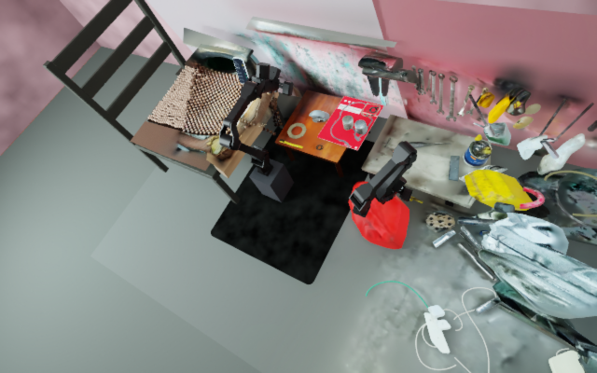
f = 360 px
How much farther from the viewer is the brown bead seat mat at pixel (163,104) than the blue grease tin at pixel (471,158)? (in m) Round it. -> 0.4 meters
How much farther from the viewer is the red rectangular sheet at pixel (335,130) than the point at (497,207)? (in m) Round it. -> 0.4 meters
How much farther from the viewer is the point at (166,104) than the point at (472,165)? (in m) Round it. -> 0.4 meters
How much farther from the viewer is the point at (378,112) than the point at (523,201)? (in m) Round it. -> 0.4 meters
For this image, determine the depth of the point at (468,218). (in m) Round it. -> 1.6 meters
the depth at the point at (274,185)? (in m) Round it. -> 1.9 meters
In three-dimensional space, how far apart are the point at (497,207) and the red rectangular sheet at pixel (335,130)? (in m) Round it. -> 0.8 meters
